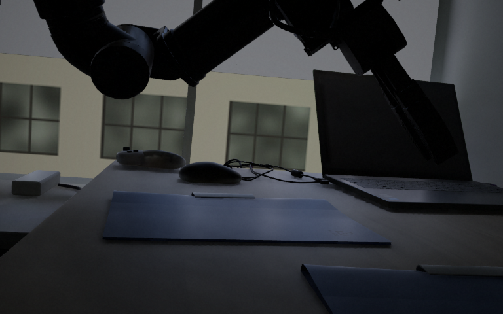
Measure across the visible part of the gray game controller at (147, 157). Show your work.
Real size ≈ 13.8 cm
Edge pixels: (116, 154), (185, 162)
Apparent size = √((185 - 116)² + (162 - 154)²) = 69 px
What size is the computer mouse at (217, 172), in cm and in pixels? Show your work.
Real size ≈ 10.9 cm
Edge pixels: (179, 171), (239, 173)
Apparent size = √((239 - 179)² + (173 - 171)²) = 60 px
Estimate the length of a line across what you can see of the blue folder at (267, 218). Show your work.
Real size ≈ 30.8 cm
Edge pixels: (108, 215), (354, 220)
Apparent size = √((354 - 108)² + (220 - 215)²) = 246 px
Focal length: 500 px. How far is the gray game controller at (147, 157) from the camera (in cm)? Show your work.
Distance from the camera = focal length × real size / apparent size = 500 × 13.8 / 69 = 100.0 cm
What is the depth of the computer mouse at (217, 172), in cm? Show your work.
Distance from the camera = focal length × real size / apparent size = 500 × 10.9 / 60 = 90.8 cm
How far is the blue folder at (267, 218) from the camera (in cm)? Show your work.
Distance from the camera = focal length × real size / apparent size = 500 × 30.8 / 246 = 62.6 cm
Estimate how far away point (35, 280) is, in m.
0.371
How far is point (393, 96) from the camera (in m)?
0.549
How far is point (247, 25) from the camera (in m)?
0.651
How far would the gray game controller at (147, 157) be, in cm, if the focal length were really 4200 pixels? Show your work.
Distance from the camera = focal length × real size / apparent size = 4200 × 13.8 / 69 = 840.0 cm
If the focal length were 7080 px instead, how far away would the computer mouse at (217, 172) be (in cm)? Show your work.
Distance from the camera = focal length × real size / apparent size = 7080 × 10.9 / 60 = 1286.2 cm
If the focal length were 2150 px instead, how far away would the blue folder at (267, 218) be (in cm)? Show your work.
Distance from the camera = focal length × real size / apparent size = 2150 × 30.8 / 246 = 269.2 cm
